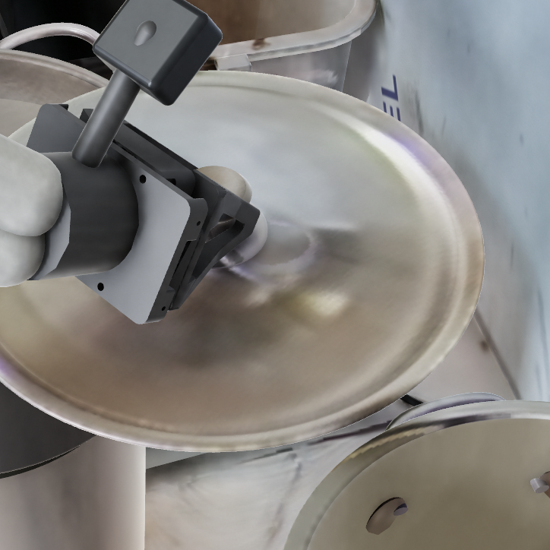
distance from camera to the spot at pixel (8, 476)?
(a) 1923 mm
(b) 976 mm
b
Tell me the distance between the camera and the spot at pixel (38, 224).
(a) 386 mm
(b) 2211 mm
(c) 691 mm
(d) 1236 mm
c
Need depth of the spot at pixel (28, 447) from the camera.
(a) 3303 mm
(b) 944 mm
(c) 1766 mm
b
